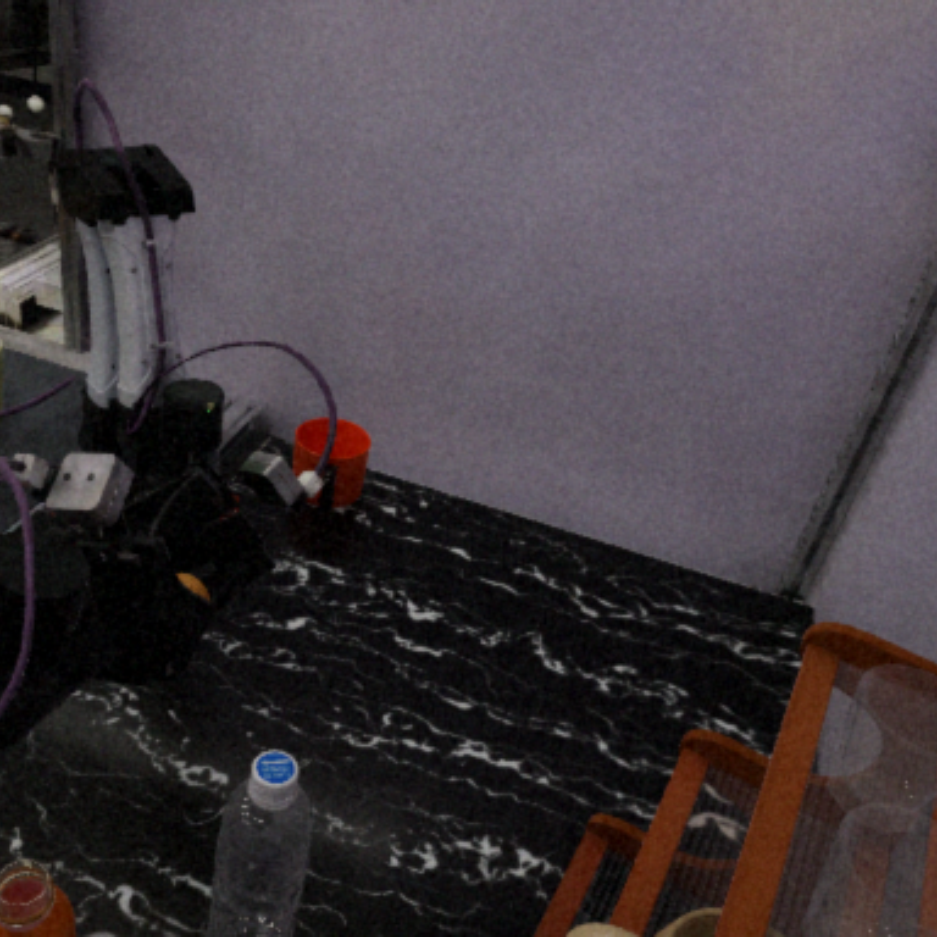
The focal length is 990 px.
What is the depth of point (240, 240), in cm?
130.2
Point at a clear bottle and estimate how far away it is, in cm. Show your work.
Position in the image: (264, 884)
Edge pixels: (215, 855), (306, 868)
Apparent size = sqrt((306 - 215)**2 + (868 - 855)**2) = 92 px
Physical size ~ 6.2 cm
Depth = focal length * physical size / apparent size = 990 * 6.2 / 92 = 66.7 cm
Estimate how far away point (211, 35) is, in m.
1.18
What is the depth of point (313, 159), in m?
1.21
